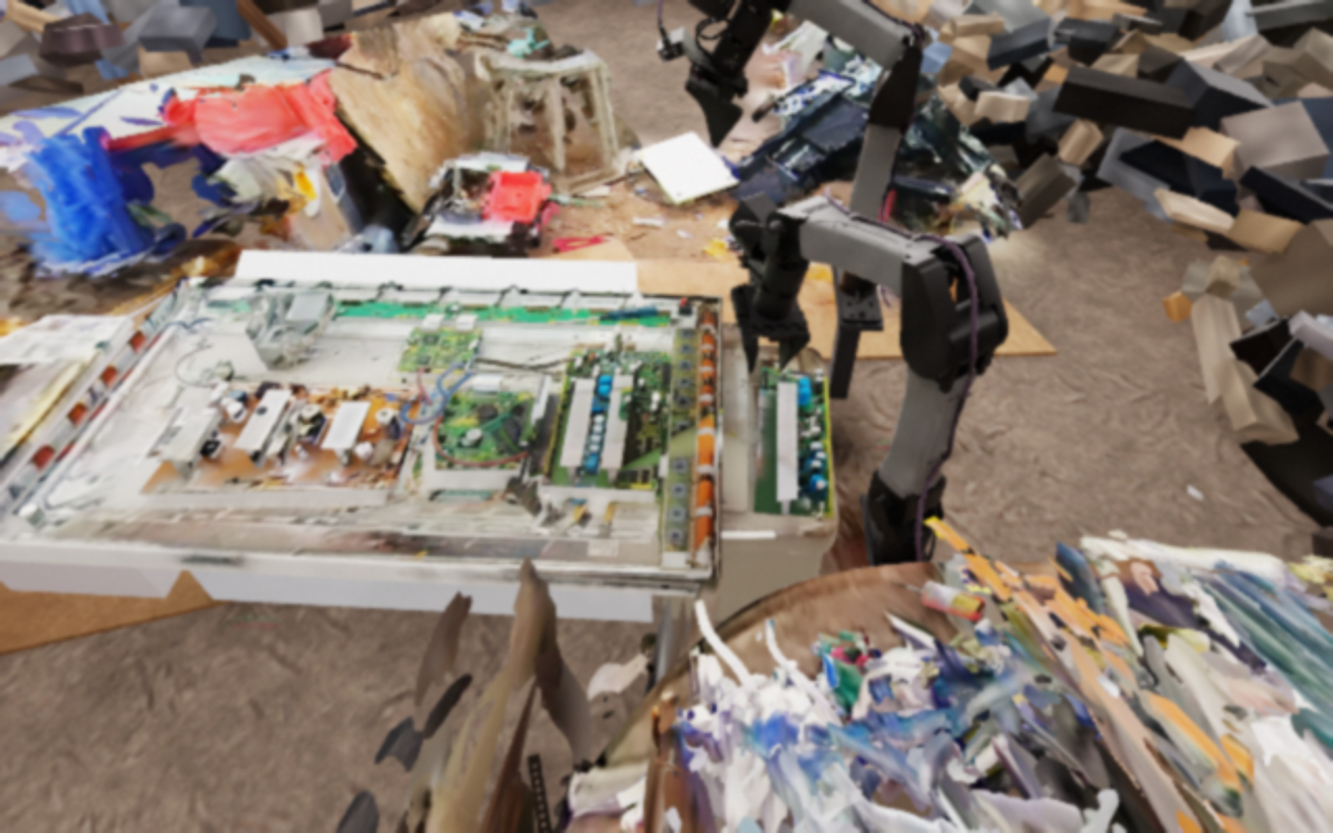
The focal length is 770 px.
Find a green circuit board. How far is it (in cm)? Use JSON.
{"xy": [798, 488], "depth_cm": 113.4}
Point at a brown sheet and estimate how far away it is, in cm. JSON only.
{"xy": [44, 615], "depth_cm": 133.3}
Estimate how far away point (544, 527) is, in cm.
107.0
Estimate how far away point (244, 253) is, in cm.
152.7
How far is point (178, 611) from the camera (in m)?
1.331
